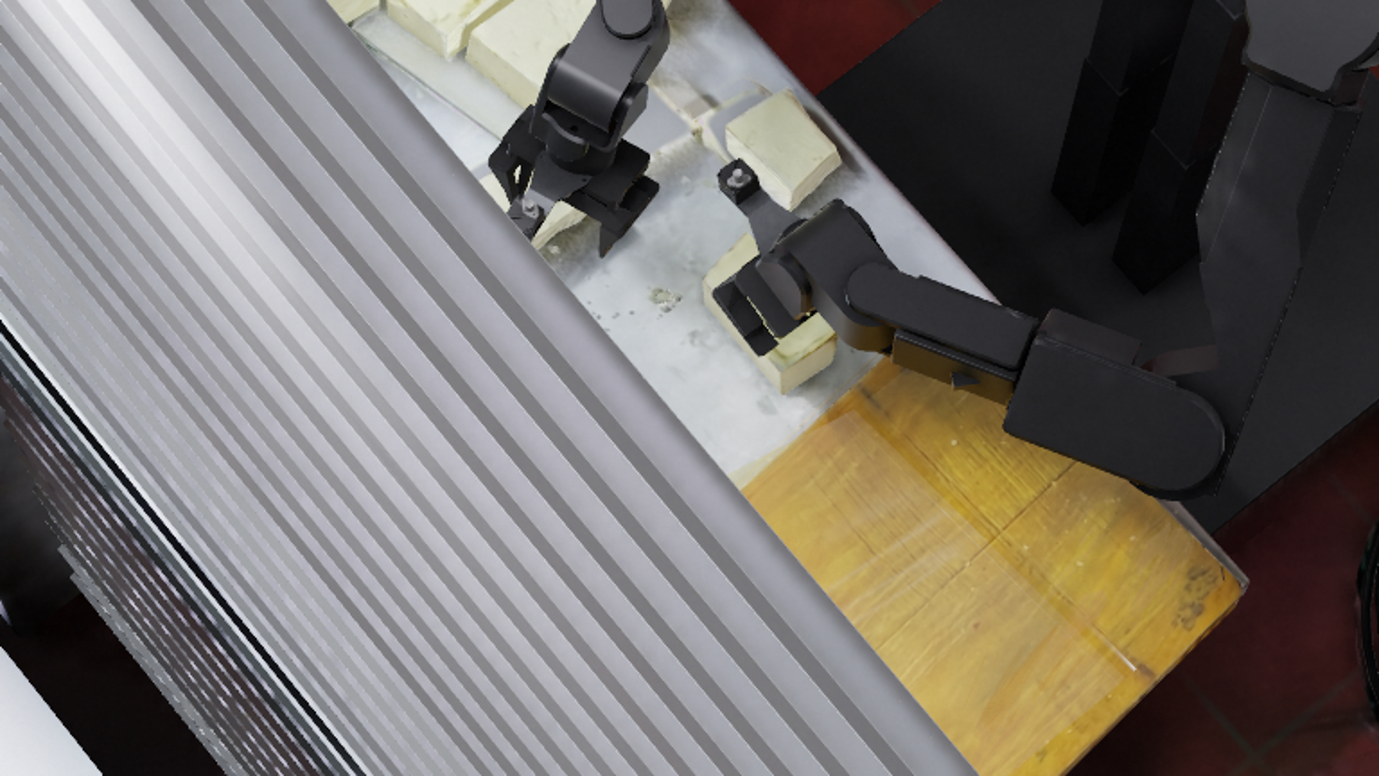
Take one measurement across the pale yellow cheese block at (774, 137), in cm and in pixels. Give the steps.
Real span ≈ 8.8 cm
Edge pixels: (749, 109), (818, 184)
Span in the image = √((818 - 749)² + (184 - 109)²) = 102 px
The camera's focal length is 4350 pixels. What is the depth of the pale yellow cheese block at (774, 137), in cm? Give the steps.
Depth = focal length × real span / span in the image = 4350 × 8.8 / 102 = 375.3 cm
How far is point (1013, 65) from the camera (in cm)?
444.6
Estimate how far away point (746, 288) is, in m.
3.51
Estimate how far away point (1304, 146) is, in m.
3.28
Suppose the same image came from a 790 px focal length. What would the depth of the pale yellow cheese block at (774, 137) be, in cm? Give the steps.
Depth = focal length × real span / span in the image = 790 × 8.8 / 102 = 68.2 cm
